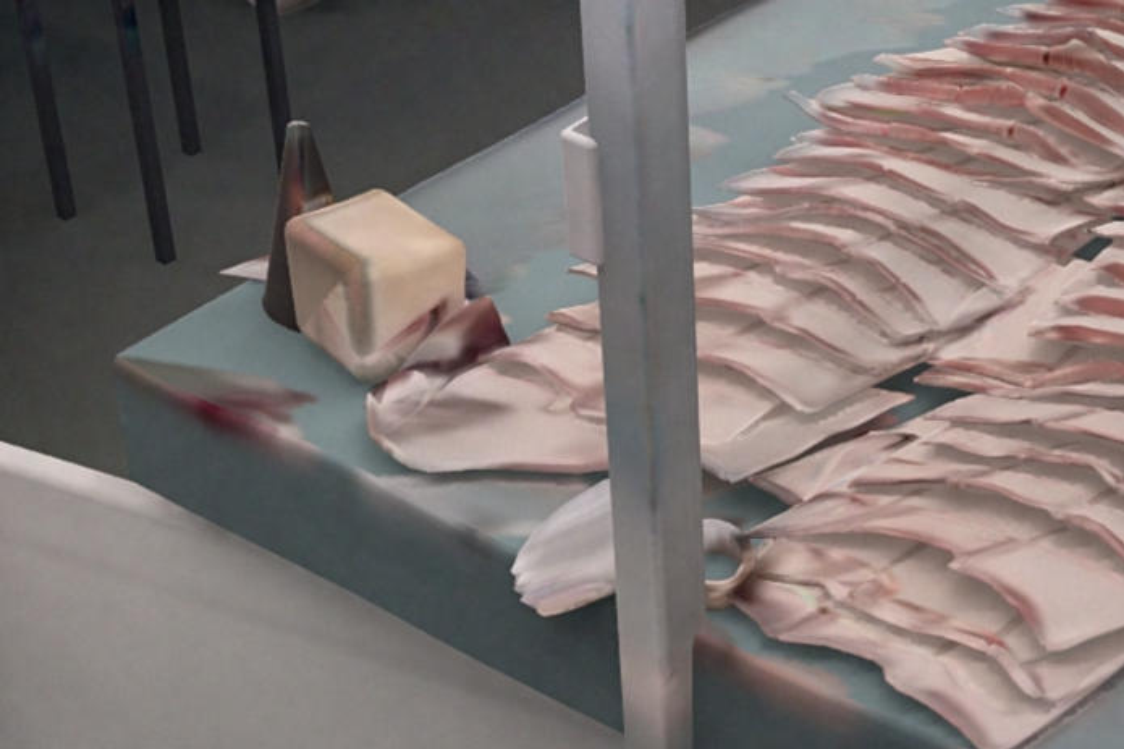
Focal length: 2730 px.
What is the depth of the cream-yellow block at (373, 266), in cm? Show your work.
Actual size ≈ 14.0 cm
Edge pixels: (305, 336), (422, 217)
Apparent size = sqrt((422 - 305)^2 + (336 - 217)^2) = 167 px
Depth = focal length * actual size / apparent size = 2730 * 14.0 / 167 = 228.9 cm
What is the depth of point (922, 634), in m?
1.898
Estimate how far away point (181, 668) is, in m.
2.481
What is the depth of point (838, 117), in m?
2.442
